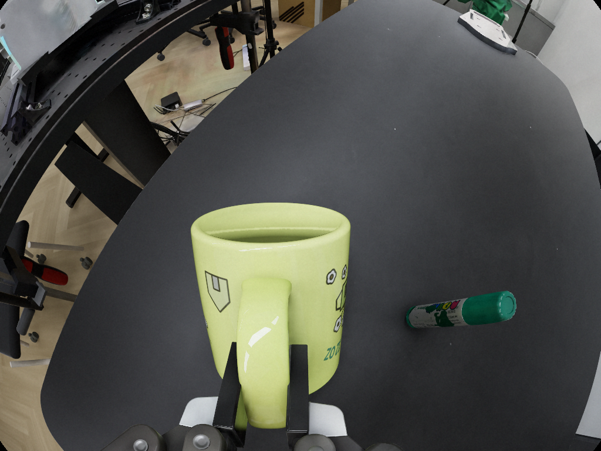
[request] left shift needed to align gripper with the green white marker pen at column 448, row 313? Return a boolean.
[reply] False
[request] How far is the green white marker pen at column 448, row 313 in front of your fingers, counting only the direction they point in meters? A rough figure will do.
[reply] 0.04 metres ahead.
